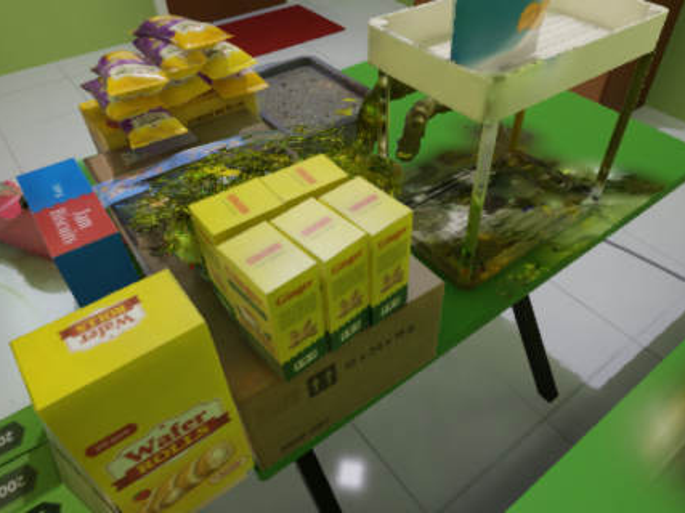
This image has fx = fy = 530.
Q: How far is the small shelf rack near (408, 45) from me, looking through this camera?
A: 55.1 centimeters
B: 100.2 centimeters
A: A
Q: Find the depth of the yellow box near (284, 332).
A: 73.9 centimeters
B: 40.4 centimeters
A: B
Q: Can you estimate how far the wrapped cake near (186, 68) is from the small shelf rack near (408, 45)?
A: 29.0 centimeters
B: 17.9 centimeters
A: A
